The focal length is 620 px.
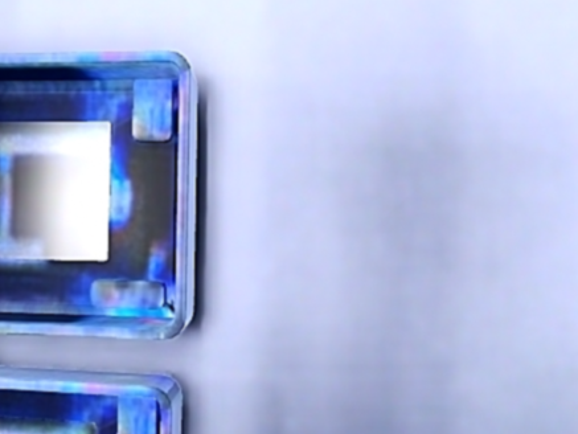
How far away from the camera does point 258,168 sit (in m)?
0.174

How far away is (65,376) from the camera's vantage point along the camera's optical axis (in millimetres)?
158

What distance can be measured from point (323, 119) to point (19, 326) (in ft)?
0.320

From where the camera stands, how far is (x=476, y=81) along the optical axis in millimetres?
176

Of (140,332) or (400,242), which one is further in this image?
(400,242)

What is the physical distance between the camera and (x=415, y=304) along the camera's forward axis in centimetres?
17.3

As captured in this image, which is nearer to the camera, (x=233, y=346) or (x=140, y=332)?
(x=140, y=332)

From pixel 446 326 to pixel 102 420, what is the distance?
0.318 ft

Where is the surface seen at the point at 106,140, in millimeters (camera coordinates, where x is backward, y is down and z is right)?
(-167, -21, -50)

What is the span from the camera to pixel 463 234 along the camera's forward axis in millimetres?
174

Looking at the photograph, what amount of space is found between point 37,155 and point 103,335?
5.5 cm

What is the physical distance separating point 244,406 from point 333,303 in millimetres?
38

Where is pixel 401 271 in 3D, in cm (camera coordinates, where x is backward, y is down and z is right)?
(-17.3, 1.5, 3.0)

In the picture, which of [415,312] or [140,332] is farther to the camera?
[415,312]

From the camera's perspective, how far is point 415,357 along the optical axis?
172 millimetres

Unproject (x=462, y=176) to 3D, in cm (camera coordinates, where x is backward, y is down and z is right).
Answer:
(-17.5, -1.1, 4.5)

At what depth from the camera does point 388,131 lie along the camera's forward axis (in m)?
0.175

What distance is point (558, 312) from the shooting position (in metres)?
0.173

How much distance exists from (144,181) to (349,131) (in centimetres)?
5.8

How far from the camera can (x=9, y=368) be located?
0.537ft

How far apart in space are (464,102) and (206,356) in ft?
0.322
